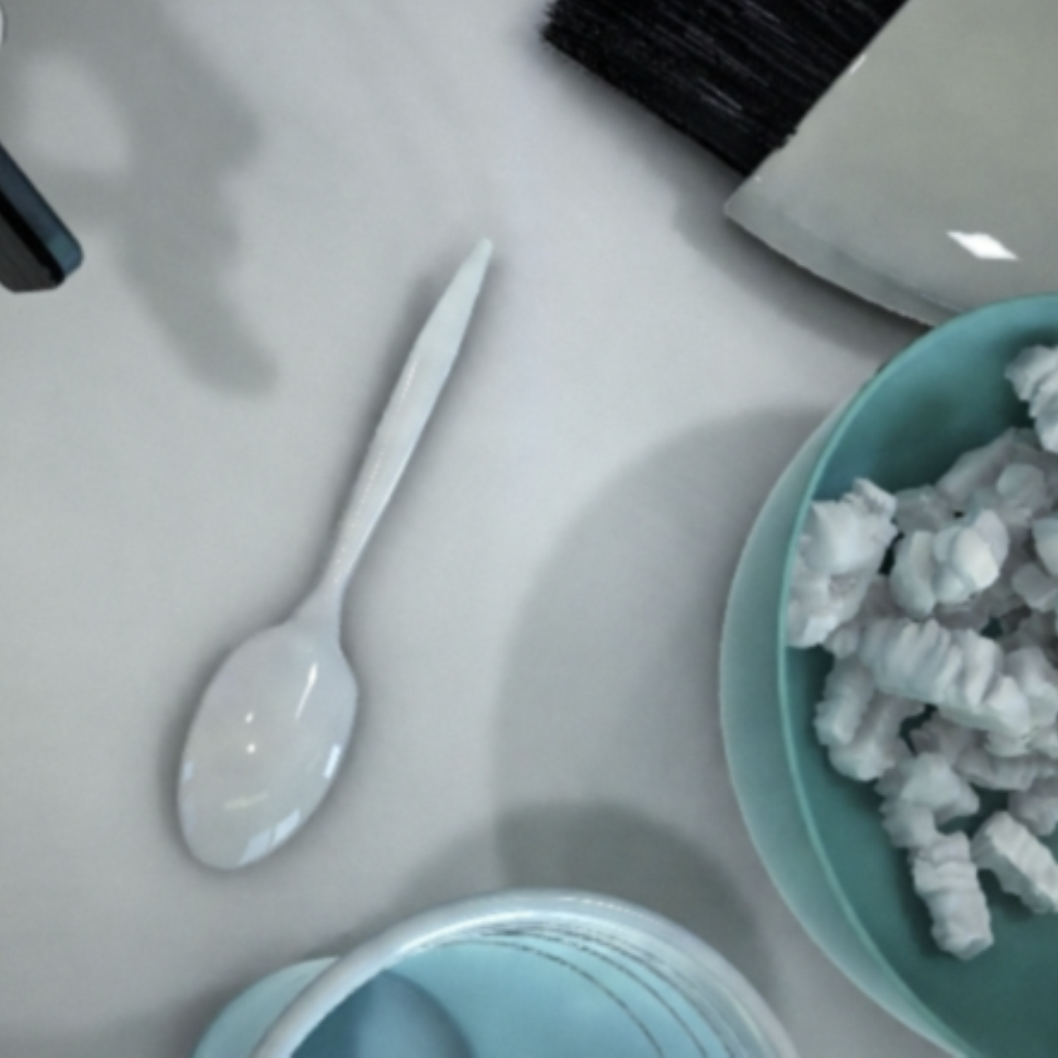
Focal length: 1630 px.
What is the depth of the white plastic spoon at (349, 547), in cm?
34.6
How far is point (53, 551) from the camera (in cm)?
32.9
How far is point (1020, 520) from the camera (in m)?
0.38
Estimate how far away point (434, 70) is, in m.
0.39
